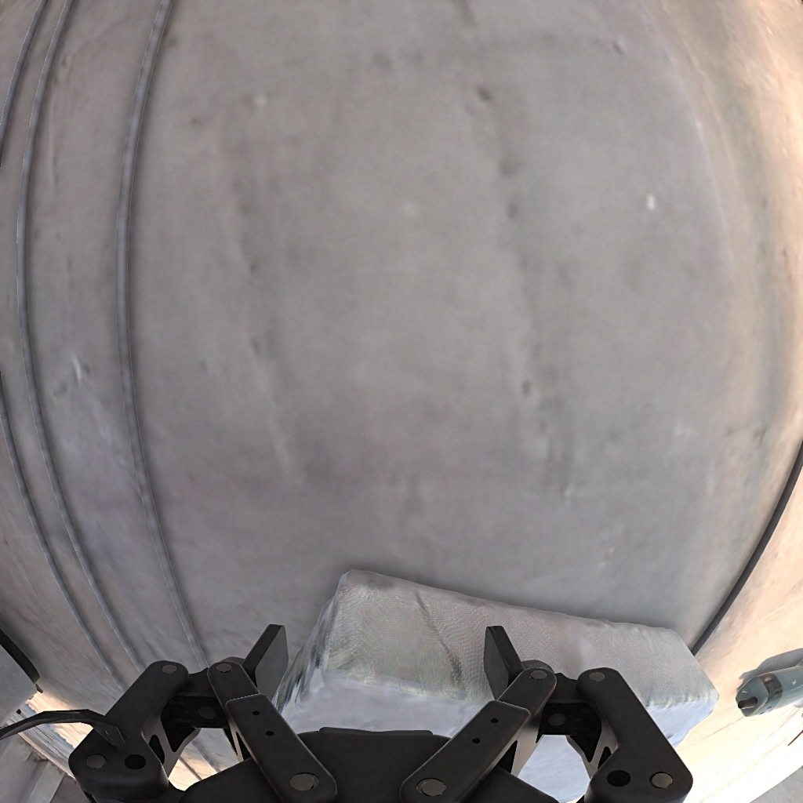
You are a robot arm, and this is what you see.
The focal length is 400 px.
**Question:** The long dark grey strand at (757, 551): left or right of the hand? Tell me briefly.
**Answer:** Right, that's it.

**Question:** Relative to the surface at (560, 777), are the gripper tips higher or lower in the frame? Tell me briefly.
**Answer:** In the frame, the gripper tips appear higher than the surface at (560, 777).

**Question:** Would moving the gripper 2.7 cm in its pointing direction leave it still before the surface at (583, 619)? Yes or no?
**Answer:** Yes.

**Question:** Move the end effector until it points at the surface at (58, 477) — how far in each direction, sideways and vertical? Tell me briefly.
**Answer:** Jog 21 cm left and 5 cm up.

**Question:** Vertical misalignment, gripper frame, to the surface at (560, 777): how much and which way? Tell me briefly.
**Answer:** Move 14 cm down.

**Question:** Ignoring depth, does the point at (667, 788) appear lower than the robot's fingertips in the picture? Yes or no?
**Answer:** Yes.

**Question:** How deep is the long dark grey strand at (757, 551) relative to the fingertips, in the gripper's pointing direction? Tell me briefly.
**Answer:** Roughly 3 cm.

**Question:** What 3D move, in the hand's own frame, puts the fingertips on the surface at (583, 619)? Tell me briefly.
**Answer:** Shift 12 cm right, 3 cm down and 5 cm forward.

